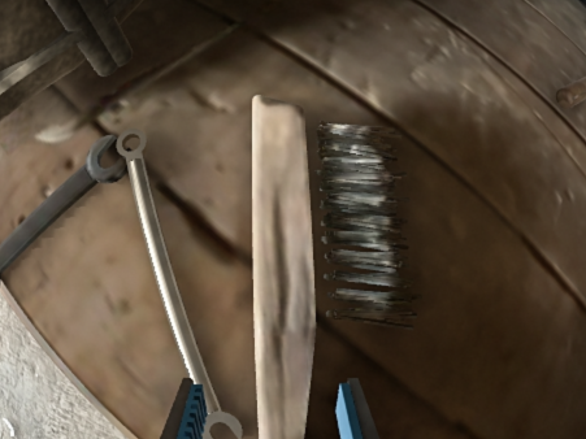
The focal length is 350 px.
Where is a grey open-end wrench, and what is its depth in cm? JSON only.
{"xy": [79, 182], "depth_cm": 16.6}
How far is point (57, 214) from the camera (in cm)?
16.5
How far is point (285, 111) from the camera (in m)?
0.15
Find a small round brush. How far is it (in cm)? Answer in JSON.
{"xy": [564, 95], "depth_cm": 17.6}
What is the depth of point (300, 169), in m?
0.15
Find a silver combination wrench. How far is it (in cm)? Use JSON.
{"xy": [164, 273], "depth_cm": 15.3}
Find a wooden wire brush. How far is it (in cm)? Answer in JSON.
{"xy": [287, 217], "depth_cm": 14.3}
